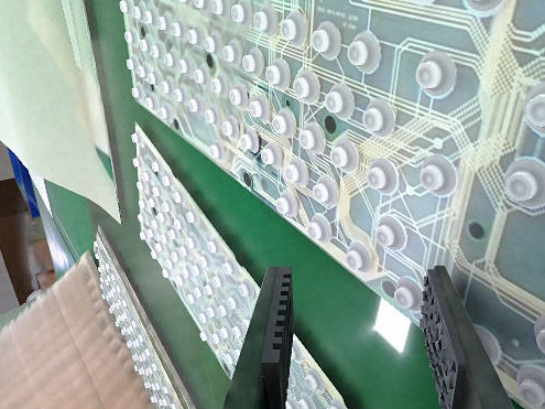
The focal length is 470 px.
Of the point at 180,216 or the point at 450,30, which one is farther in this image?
the point at 180,216

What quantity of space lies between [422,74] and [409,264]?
65mm

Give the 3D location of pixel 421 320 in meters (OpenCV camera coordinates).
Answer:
(0.047, 0.036, 0.145)

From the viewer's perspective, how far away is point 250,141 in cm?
22.2

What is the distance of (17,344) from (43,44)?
389 mm

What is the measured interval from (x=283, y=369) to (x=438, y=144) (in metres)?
0.074

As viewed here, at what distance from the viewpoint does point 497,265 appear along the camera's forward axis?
0.126 meters

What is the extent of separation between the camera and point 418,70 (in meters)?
0.123

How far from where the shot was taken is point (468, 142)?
0.122 meters

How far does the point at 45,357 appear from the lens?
0.638m

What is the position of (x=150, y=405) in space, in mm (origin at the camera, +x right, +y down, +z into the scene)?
(-145, 242, 607)

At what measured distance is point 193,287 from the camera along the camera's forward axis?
36.6 centimetres

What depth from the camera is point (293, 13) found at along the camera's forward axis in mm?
170

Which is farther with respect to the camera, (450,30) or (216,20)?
(216,20)

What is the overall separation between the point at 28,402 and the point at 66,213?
355 mm

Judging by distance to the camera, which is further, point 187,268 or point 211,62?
point 187,268

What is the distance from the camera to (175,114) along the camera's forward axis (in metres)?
0.301
